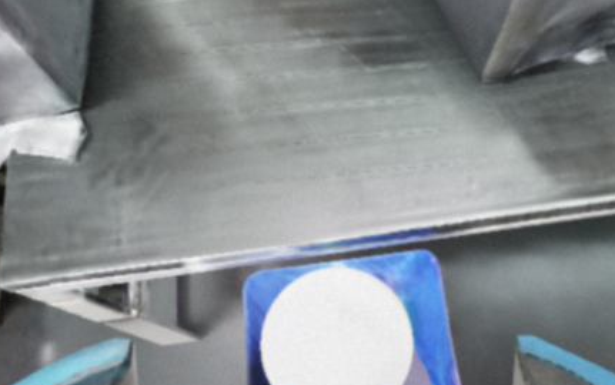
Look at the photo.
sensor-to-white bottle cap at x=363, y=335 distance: 0.121m
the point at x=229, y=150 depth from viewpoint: 0.185m
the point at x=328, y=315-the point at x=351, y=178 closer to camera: the point at x=328, y=315
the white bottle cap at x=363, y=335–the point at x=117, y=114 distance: 0.131m
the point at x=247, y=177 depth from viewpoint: 0.180m
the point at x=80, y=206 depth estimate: 0.181m
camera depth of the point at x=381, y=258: 0.175m
